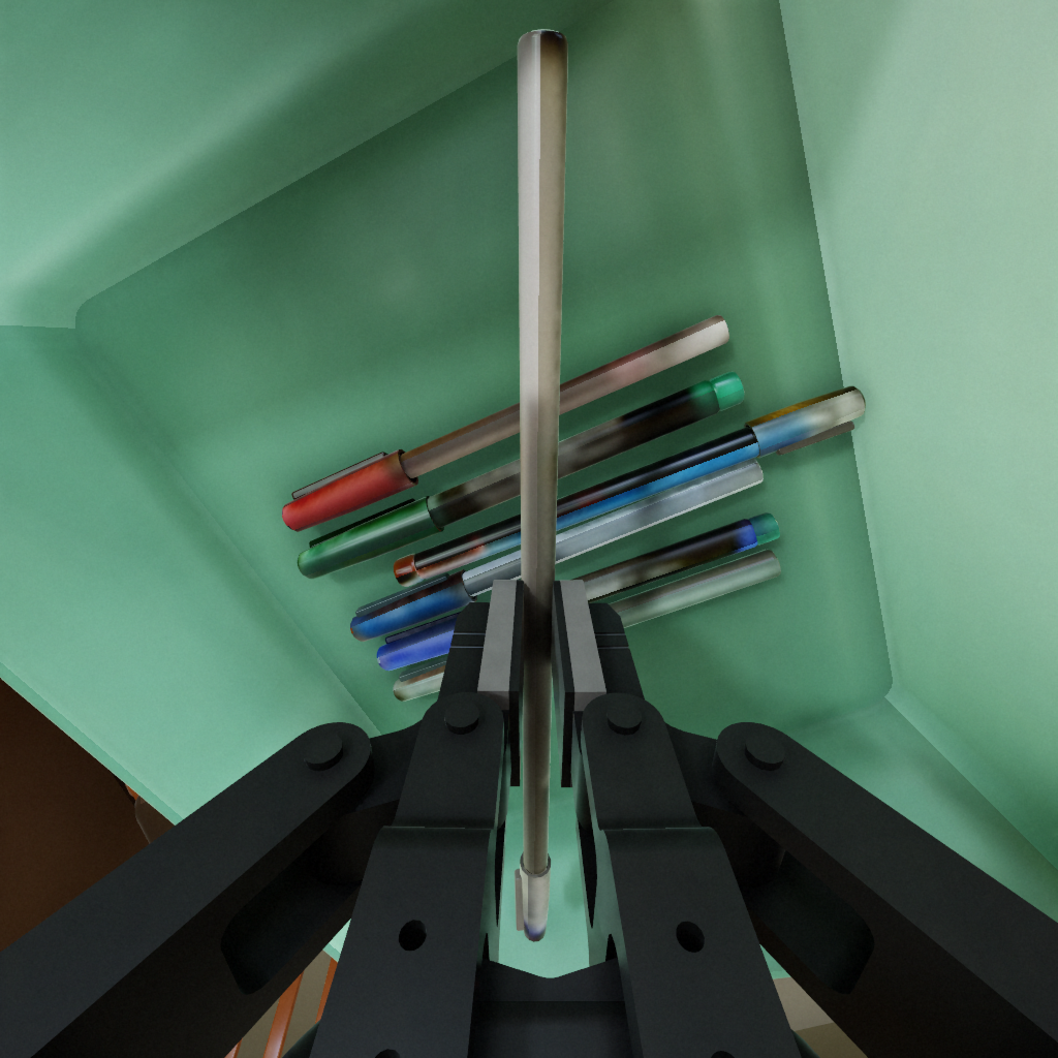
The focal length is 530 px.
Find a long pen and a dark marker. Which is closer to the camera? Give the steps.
Long pen: at (535, 217), depth: about 8.2 cm
Dark marker: at (691, 402), depth: about 14.5 cm
Comparison: 8.2 < 14.5
Answer: long pen
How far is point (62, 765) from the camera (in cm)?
93.2
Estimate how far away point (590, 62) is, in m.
0.119
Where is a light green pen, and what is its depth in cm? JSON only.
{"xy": [718, 585], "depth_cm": 17.0}
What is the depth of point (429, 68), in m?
0.112
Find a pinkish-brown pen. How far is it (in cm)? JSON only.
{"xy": [663, 360], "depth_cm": 14.0}
